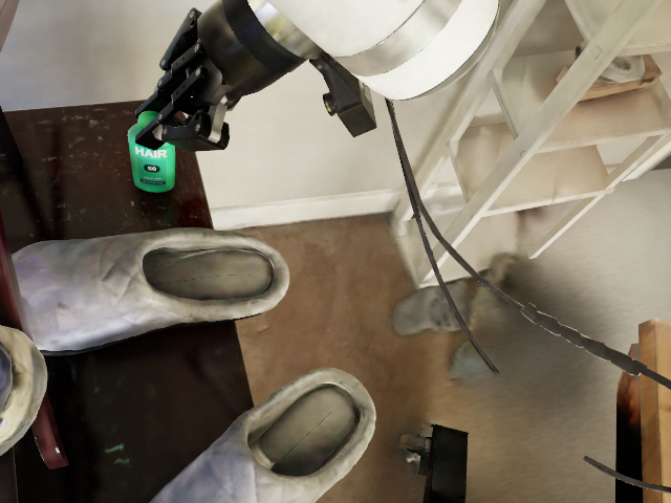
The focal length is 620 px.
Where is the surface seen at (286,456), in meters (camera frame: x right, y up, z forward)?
(-0.041, -0.174, 0.527)

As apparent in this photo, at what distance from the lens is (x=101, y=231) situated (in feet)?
1.96

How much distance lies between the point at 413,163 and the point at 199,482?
1.13 meters

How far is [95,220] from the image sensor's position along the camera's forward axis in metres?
0.60

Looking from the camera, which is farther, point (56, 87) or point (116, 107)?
point (56, 87)

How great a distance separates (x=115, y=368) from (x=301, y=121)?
755 millimetres

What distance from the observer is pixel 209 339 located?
1.895ft

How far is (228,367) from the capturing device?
0.57 m

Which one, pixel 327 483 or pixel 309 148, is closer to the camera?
pixel 327 483

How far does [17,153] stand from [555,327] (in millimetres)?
501

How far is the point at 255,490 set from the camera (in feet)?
1.49

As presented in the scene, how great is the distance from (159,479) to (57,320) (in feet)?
0.52

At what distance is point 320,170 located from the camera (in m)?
1.40

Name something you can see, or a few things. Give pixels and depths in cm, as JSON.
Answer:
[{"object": "grey slipper", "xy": [71, 299], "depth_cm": 49.2}]

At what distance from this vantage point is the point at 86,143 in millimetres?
633

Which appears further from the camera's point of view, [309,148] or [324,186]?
[324,186]

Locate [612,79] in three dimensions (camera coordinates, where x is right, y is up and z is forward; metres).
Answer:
(0.457, 0.284, 1.022)

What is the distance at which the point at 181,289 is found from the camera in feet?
1.86
